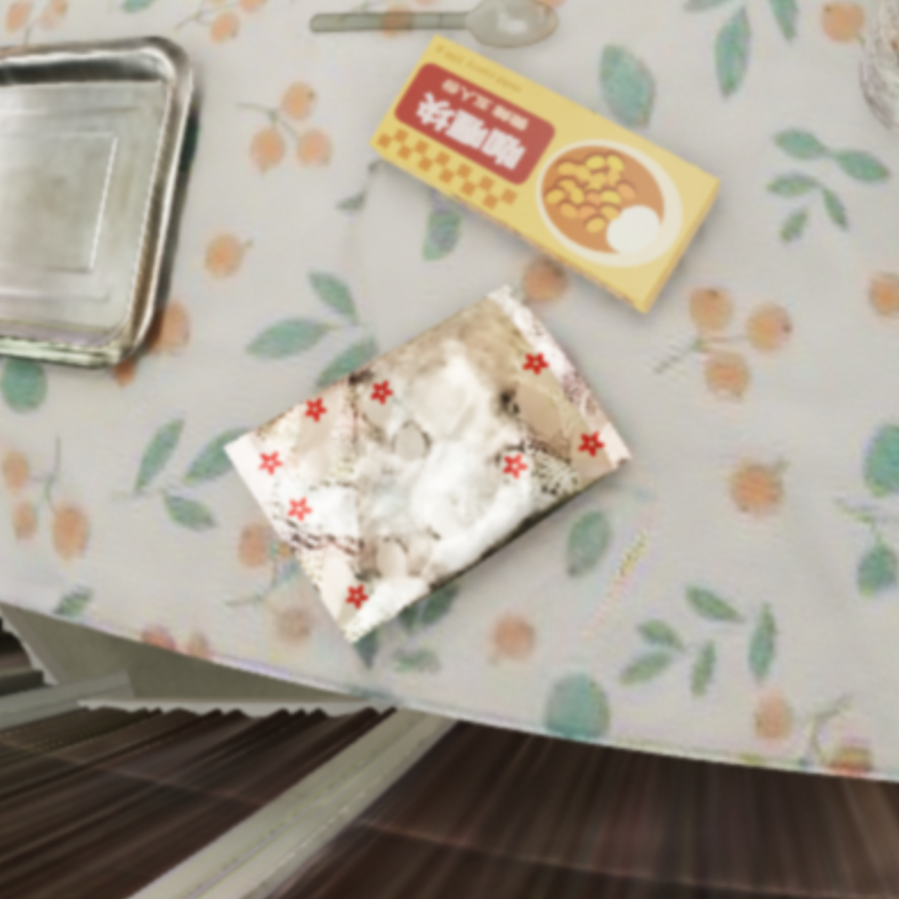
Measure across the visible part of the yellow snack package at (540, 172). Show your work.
Physical size ≈ 6.6 cm
Opposite edges: (507, 230), (581, 105)
Apparent size = sqrt((581 - 507)^2 + (230 - 105)^2) = 145 px
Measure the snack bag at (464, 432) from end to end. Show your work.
Physical size ≈ 14.8 cm
Opposite edges: (287, 547), (570, 364)
Apparent size = sqrt((570 - 287)^2 + (547 - 364)^2) = 337 px
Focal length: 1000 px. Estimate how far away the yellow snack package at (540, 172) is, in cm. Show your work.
Depth = focal length * physical size / apparent size = 1000 * 6.6 / 145 = 45.5 cm
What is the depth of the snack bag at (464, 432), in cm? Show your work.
Depth = focal length * physical size / apparent size = 1000 * 14.8 / 337 = 43.9 cm
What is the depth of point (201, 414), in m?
0.494
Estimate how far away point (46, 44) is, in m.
0.539
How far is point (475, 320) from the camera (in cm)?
43.7
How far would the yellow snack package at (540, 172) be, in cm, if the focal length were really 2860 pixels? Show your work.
Depth = focal length * physical size / apparent size = 2860 * 6.6 / 145 = 130.2 cm
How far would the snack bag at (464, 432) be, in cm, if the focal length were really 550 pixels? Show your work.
Depth = focal length * physical size / apparent size = 550 * 14.8 / 337 = 24.2 cm
